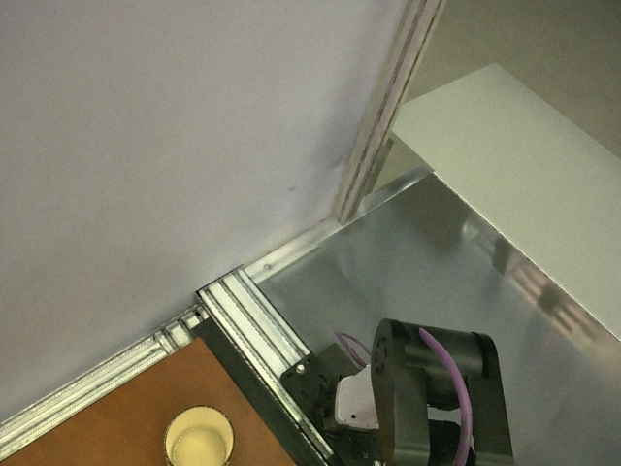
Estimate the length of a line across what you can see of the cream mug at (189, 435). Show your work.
Real span ~ 9.0 cm
Edge pixels: (164, 435), (235, 435)
Span in the image = 235 - 164 = 71 px
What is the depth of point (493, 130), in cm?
133.6
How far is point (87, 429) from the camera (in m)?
0.72
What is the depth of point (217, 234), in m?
0.77
